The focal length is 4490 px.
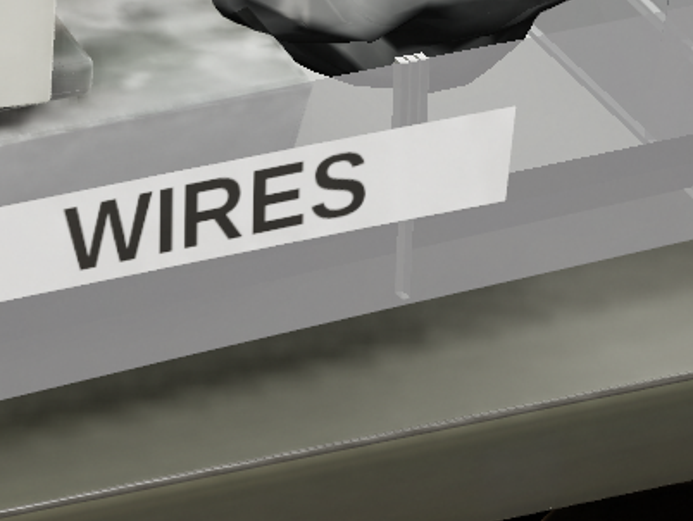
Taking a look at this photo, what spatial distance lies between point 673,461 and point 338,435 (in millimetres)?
72

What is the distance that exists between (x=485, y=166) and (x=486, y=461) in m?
0.054

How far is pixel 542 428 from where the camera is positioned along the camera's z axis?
820 mm

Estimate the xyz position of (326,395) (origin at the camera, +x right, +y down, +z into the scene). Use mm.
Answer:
(-4, 25, 813)

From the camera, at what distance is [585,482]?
83.2 centimetres

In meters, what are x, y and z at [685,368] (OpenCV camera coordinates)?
(0.063, 0.020, 0.831)

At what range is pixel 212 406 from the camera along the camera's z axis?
0.808 metres

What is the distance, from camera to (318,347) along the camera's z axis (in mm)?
826

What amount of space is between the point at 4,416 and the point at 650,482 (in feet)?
0.411

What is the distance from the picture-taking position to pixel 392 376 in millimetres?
820

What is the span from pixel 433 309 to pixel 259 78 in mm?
67

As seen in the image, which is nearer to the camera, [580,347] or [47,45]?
[47,45]

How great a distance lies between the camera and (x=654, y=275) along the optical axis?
857 mm

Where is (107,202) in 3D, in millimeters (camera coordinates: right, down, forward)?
(-41, -10, 774)

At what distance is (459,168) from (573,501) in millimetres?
69

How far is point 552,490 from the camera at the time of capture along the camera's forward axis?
2.722 feet

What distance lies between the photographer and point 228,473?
79.3 centimetres

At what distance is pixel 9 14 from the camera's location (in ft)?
2.505
